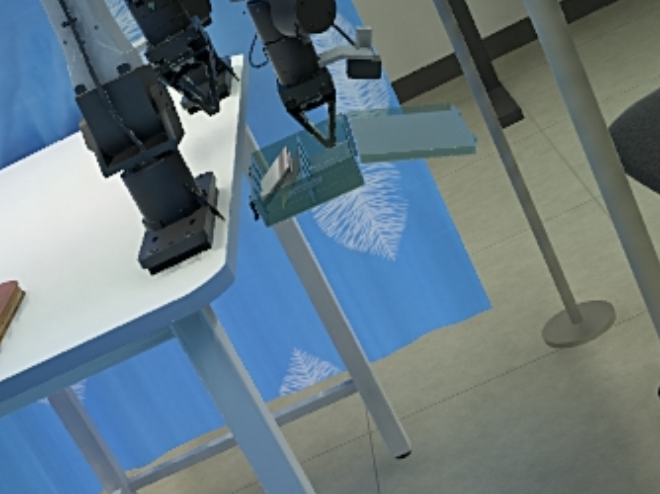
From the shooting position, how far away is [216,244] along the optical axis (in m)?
1.170

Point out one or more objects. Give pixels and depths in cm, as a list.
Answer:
- green box [307, 192]: 144.6 cm

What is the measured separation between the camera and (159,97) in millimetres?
1206

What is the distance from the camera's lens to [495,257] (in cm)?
278.1

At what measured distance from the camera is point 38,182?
5.990 ft

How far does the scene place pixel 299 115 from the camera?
1.596 meters

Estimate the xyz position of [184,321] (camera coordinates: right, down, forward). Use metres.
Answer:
(-0.133, 0.068, 1.148)

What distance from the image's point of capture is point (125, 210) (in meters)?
1.443

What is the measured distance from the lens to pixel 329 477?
2.243 meters

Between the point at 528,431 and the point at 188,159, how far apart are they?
853 millimetres

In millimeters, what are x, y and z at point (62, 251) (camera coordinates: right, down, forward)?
(-298, 6, 1406)

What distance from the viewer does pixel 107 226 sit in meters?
1.416
